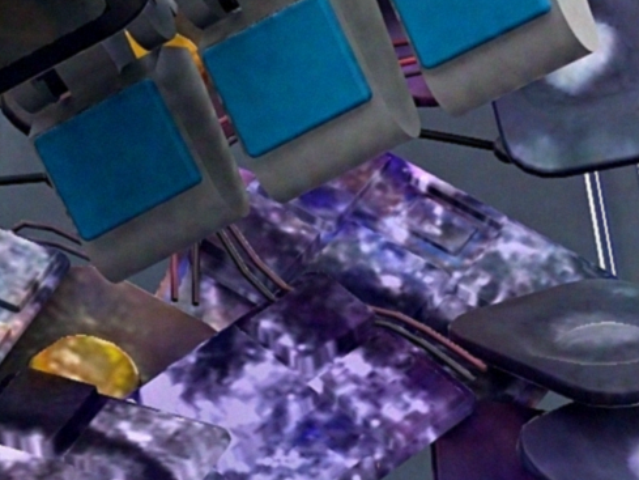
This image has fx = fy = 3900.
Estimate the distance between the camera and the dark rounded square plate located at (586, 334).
~0.641 metres.
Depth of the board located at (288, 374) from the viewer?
~0.637 metres.
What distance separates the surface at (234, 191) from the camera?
~0.616 metres.
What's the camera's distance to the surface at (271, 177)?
~0.603 metres.
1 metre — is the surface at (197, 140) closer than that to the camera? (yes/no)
Yes.
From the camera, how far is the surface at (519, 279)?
~0.670 metres.
